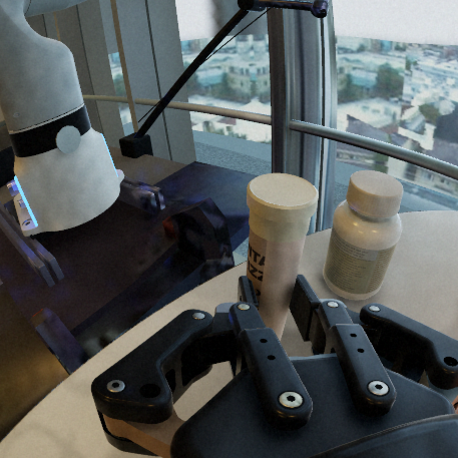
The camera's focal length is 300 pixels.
Gripper-to-white bottle seen at 370,256 alignment offset, please.
A) left by 7.8 centimeters; up by 0.8 centimeters
B) right by 7.8 centimeters; up by 0.8 centimeters
B) right by 7.8 centimeters; up by 0.8 centimeters
Is the white bottle seen at 370,256 still farther away than 7 centimeters along the line the tool tip is pointing?
A) No
B) Yes
A) No
